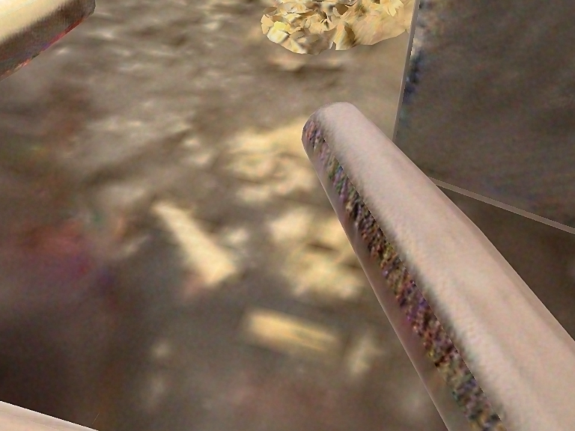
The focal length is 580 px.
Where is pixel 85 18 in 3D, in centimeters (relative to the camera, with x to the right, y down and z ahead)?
(-13.7, -13.4, 39.7)

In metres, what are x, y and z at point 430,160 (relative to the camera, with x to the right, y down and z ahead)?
(0.067, -0.026, 0.273)

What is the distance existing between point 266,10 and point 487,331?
27.5 centimetres

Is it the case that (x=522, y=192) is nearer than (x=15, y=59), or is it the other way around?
(x=522, y=192)

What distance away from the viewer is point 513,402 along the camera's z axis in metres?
0.17

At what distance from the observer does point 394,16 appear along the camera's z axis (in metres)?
0.36

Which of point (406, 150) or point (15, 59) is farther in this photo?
point (15, 59)

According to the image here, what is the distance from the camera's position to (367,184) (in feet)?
0.78

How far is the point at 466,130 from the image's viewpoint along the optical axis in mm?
253

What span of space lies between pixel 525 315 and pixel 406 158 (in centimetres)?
9.1

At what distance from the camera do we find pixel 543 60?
216mm

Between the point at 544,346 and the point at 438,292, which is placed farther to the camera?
the point at 438,292

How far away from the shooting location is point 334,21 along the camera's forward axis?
1.270 feet

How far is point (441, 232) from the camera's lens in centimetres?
21.0

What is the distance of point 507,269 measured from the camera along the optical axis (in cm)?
20.2

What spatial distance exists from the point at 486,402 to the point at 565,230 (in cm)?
12.1

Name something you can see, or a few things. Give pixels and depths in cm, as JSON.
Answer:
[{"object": "pinkish-brown handle", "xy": [450, 298], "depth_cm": 19.2}]

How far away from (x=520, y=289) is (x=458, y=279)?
0.81 inches
